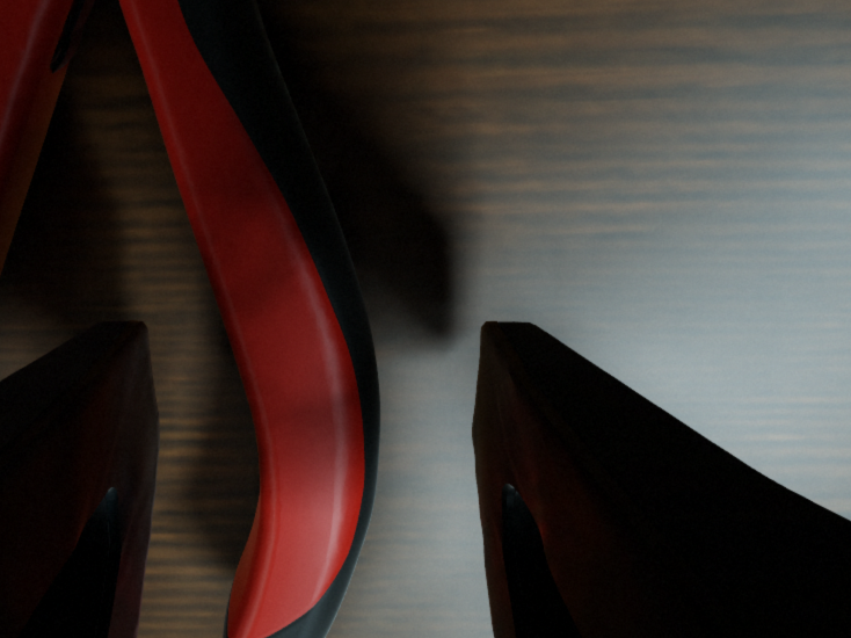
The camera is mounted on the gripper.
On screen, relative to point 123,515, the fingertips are higher.
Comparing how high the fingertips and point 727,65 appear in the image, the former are lower.
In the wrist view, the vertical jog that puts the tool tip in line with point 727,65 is 26 mm up.
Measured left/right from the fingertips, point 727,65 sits 36 mm right.
